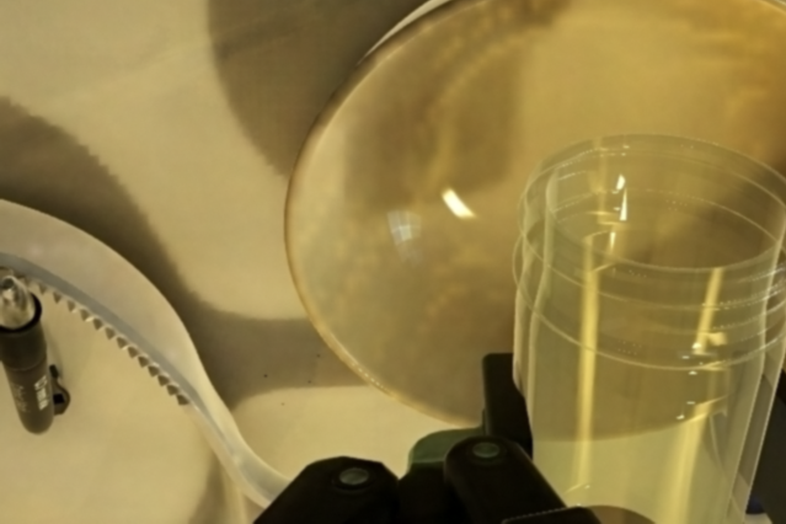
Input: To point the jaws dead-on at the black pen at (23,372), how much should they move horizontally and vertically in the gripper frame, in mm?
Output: 146 mm to the left / 18 mm down
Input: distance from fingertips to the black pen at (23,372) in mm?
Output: 157 mm
